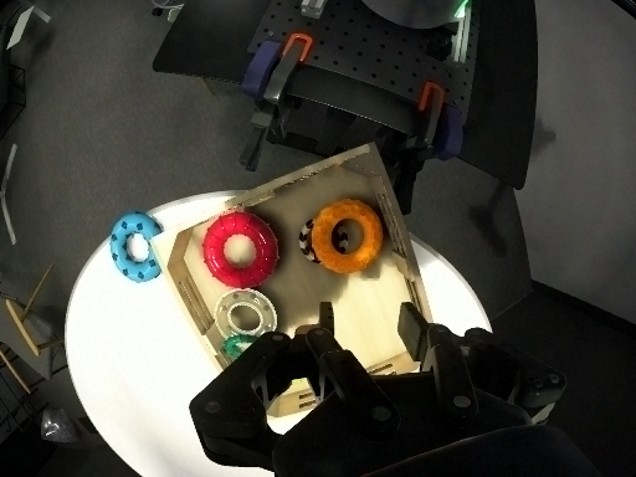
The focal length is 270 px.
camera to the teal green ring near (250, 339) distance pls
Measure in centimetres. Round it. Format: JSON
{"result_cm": 31}
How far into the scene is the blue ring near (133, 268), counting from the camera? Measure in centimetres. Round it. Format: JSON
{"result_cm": 31}
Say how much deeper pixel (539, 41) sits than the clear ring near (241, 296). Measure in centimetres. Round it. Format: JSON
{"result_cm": 38}
